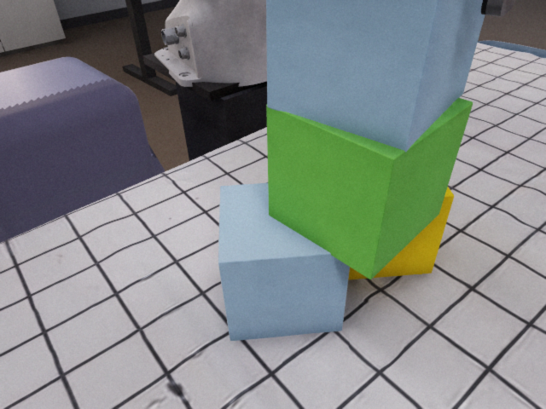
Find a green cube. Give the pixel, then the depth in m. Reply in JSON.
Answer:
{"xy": [379, 215], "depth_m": 0.179}

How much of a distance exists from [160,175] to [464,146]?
31.3 centimetres

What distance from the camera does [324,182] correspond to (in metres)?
0.195

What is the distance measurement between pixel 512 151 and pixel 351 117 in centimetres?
32.8

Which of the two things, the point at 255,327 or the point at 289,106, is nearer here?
the point at 289,106

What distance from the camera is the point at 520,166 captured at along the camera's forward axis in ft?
1.315

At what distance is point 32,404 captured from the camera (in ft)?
0.745

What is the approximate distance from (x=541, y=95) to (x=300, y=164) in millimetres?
484

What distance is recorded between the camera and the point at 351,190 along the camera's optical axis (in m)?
0.185

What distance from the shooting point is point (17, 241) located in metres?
0.335

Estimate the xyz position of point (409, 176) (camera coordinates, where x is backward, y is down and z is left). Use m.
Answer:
(-0.181, -0.012, -0.060)

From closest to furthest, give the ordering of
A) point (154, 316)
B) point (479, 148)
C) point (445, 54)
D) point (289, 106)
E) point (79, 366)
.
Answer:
point (445, 54) < point (289, 106) < point (79, 366) < point (154, 316) < point (479, 148)

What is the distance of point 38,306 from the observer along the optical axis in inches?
11.07

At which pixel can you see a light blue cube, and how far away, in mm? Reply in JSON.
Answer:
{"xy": [263, 257], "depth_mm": 215}

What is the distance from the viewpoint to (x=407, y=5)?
137 mm

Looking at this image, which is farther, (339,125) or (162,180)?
(162,180)

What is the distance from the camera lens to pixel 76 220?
35.3cm

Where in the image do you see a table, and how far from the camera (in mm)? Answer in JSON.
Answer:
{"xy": [541, 54], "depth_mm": 654}

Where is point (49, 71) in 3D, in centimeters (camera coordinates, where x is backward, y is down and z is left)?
(-57.0, -18.3, 30.7)

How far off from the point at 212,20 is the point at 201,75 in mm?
73
